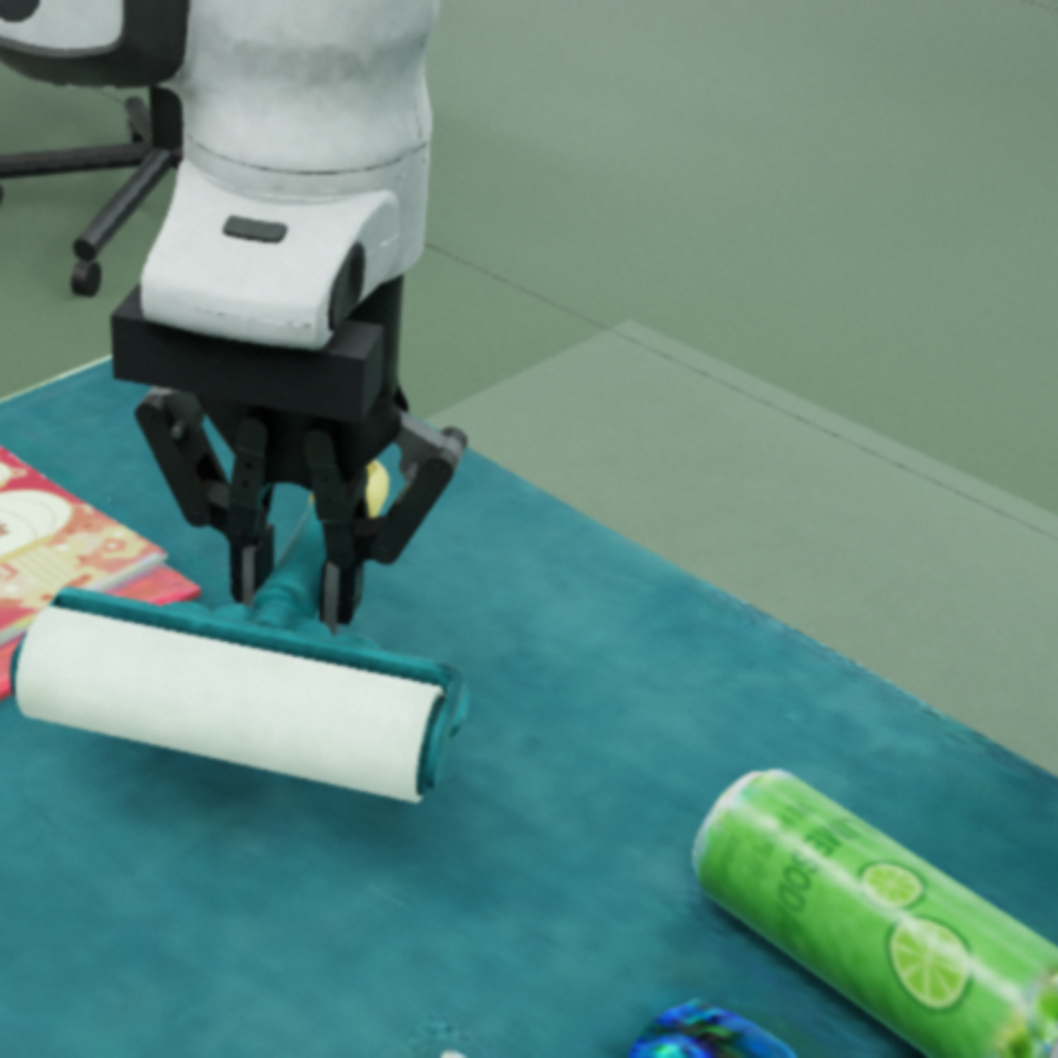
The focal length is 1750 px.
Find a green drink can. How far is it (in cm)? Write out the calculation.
Location: (1010, 984)
Edges: (853, 1000), (938, 869)
Size in the image = √((938 − 853)² + (1000 − 869)²) = 156 px
Physical size ≈ 5.7 cm
Distance = focal length × physical size / size in the image = 1750 × 5.7 / 156 = 63.9 cm
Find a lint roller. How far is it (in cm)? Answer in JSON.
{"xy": [232, 688], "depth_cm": 65.0}
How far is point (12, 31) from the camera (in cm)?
59.3
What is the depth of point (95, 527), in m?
0.883
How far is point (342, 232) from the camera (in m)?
0.584
